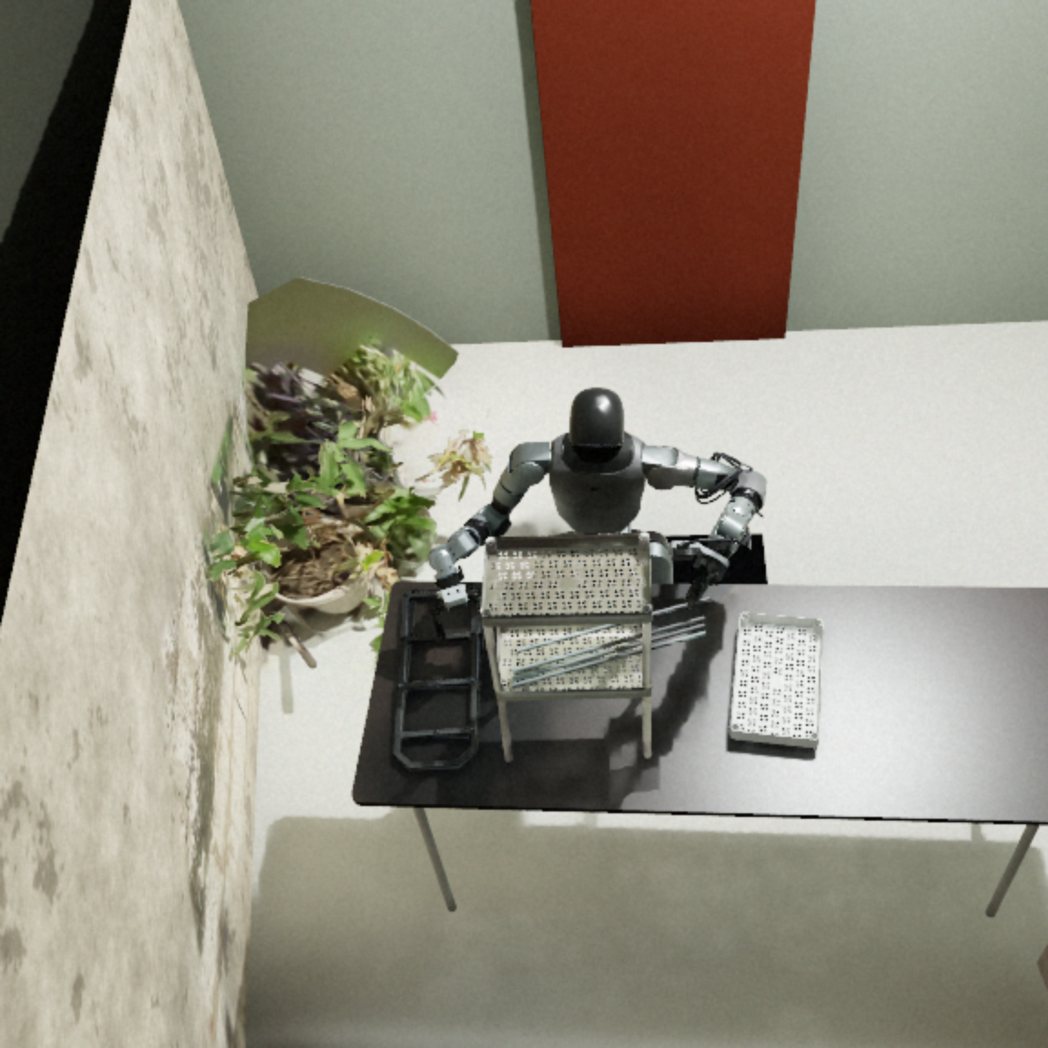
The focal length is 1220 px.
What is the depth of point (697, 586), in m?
2.378
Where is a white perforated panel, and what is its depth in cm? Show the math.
Location: (810, 624)
Edge pixels: (735, 676), (822, 684)
Apparent size = sqrt((822 - 735)^2 + (684 - 676)^2) = 87 px
Actual size ≈ 18.2 cm
Distance = focal length * actual size / apparent size = 1220 * 18.2 / 87 = 255.2 cm
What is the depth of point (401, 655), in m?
2.733
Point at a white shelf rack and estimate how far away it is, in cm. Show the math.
Location: (517, 623)
Edge pixels: (488, 649), (651, 645)
Apparent size = sqrt((651 - 488)^2 + (649 - 645)^2) = 163 px
Actual size ≈ 29.7 cm
Distance = focal length * actual size / apparent size = 1220 * 29.7 / 163 = 222.3 cm
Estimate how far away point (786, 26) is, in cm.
348.3
